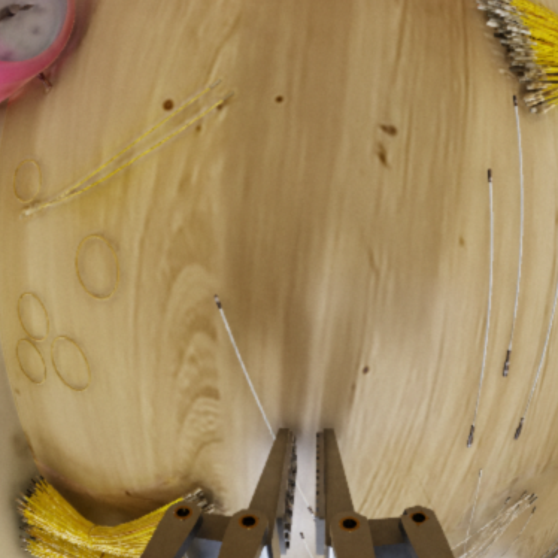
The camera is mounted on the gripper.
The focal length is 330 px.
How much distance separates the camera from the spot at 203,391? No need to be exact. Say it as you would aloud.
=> fourteen centimetres
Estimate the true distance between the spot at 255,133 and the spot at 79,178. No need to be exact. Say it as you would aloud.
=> nine centimetres
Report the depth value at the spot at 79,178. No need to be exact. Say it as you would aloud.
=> fourteen centimetres
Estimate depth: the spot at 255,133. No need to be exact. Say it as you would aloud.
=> twelve centimetres
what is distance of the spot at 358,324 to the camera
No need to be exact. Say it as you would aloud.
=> thirteen centimetres
